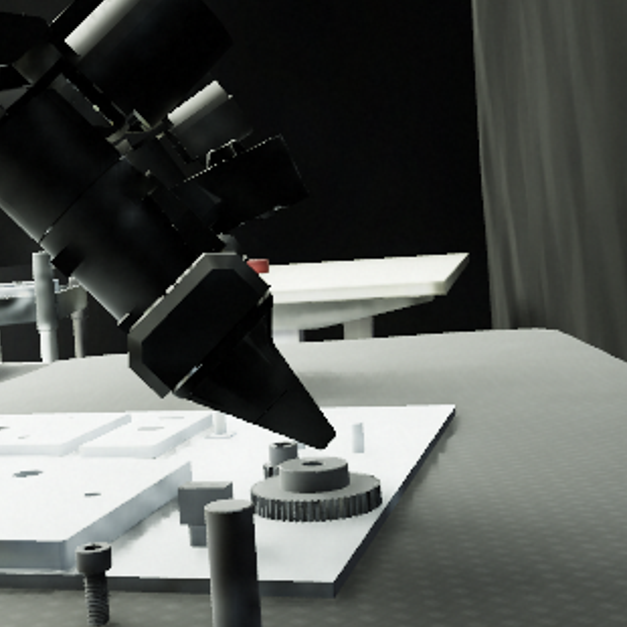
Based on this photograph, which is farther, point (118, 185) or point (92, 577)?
point (118, 185)

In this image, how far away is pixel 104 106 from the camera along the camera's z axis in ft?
1.618

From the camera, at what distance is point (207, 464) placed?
25.39 inches

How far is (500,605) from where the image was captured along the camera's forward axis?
0.406 meters

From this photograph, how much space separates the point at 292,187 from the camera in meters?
0.500

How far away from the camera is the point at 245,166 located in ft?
1.626

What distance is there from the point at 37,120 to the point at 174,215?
7.4 cm

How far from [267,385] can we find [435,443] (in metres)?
0.230

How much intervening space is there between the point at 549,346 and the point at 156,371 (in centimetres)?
77.4

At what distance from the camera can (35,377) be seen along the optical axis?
1174mm

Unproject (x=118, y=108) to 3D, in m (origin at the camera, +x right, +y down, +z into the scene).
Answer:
(-0.086, -0.091, 0.486)

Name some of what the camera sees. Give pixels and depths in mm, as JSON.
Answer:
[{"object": "large grey gear", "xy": [310, 484], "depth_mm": 519}, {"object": "grey peg", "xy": [239, 524], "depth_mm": 366}]

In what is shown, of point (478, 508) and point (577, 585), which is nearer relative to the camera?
point (577, 585)

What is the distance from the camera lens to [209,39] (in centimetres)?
49.4

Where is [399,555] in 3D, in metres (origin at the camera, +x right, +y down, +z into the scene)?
(0.036, 0.101, 0.472)

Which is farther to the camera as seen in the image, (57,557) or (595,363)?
(595,363)

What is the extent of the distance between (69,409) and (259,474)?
364 millimetres

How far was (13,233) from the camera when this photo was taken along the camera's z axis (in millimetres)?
1929
